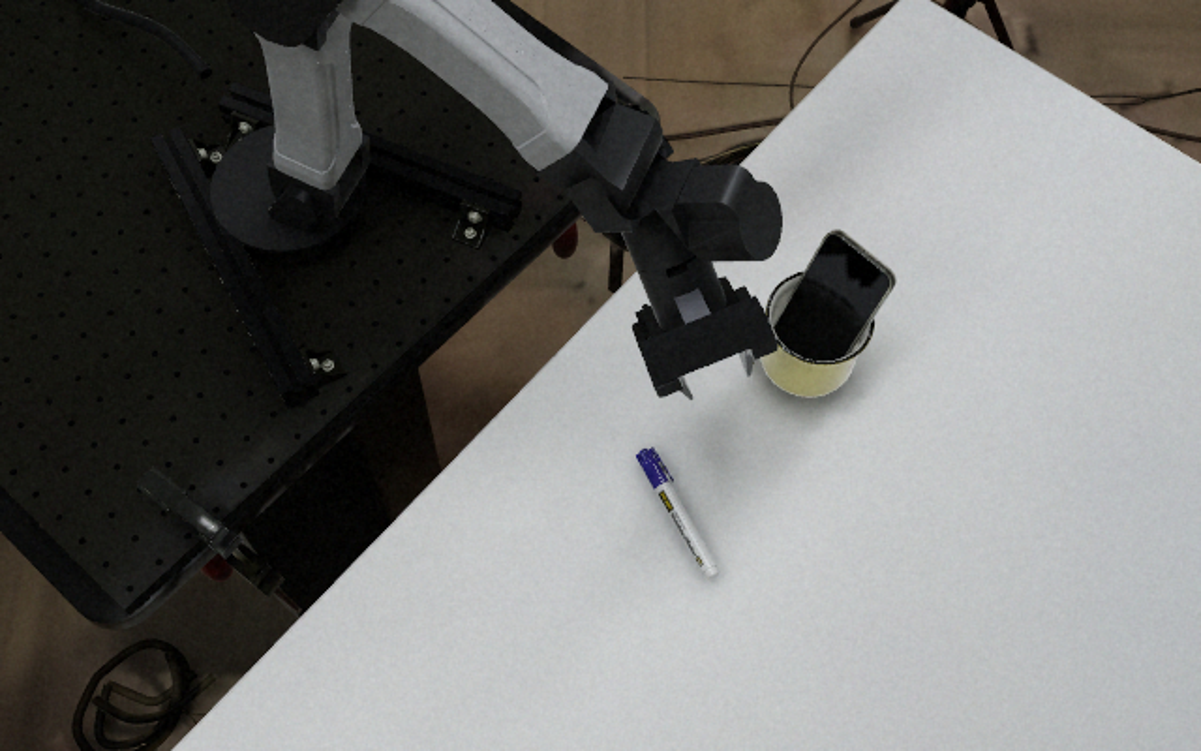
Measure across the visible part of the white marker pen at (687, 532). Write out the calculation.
True size ~ 9.6 cm
Endpoints: (660, 484), (714, 578)
Size in the image = sqrt((714 - 660)**2 + (578 - 484)**2) = 108 px
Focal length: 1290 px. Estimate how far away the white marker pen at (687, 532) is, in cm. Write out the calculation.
Depth = focal length * true size / size in the image = 1290 * 9.6 / 108 = 114.7 cm
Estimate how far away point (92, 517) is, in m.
1.056
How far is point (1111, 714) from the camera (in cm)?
108.0
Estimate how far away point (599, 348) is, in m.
1.224
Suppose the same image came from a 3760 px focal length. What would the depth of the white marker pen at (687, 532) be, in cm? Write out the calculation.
Depth = focal length * true size / size in the image = 3760 * 9.6 / 108 = 334.2 cm
